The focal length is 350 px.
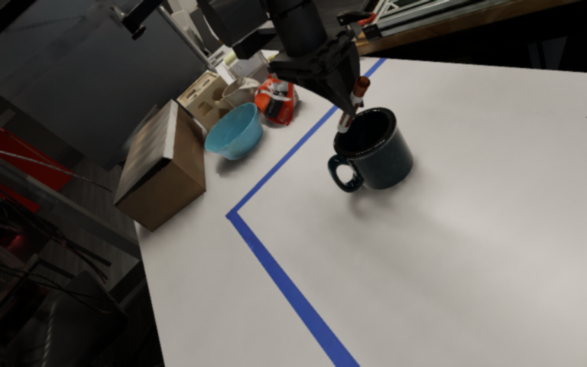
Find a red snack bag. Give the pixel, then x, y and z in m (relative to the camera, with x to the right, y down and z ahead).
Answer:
(278, 102), at (-0.038, -0.209, 0.890)

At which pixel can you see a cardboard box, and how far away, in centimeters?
(176, 183), 88.1 centimeters

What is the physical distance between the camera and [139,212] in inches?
35.45

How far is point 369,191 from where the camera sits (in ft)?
1.891

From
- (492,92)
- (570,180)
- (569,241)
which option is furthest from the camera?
(492,92)

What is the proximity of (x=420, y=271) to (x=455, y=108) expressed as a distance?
29.9 cm

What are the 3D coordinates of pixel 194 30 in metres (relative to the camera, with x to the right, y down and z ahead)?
(-0.604, -0.931, 2.115)

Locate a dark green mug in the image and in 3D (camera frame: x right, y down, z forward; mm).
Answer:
[385, 142], at (131, -58, 494)

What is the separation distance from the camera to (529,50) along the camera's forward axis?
2.254 feet

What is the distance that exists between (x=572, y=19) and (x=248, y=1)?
587 mm

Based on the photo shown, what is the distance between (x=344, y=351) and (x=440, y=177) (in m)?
0.279

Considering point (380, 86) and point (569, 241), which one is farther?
point (380, 86)

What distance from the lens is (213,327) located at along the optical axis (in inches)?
23.07

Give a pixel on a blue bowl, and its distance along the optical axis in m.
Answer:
[238, 140], 0.857 m

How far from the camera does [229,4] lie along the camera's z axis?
1.169ft

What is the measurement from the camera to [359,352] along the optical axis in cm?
41.9

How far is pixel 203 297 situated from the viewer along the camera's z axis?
65.1 cm

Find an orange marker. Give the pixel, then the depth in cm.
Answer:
(342, 126), 51.8 cm

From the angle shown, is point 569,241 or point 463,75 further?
point 463,75

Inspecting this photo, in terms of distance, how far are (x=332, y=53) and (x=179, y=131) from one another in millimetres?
717

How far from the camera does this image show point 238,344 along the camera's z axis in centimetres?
53.3

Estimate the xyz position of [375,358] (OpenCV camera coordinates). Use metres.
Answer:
(0.096, 0.204, 0.404)
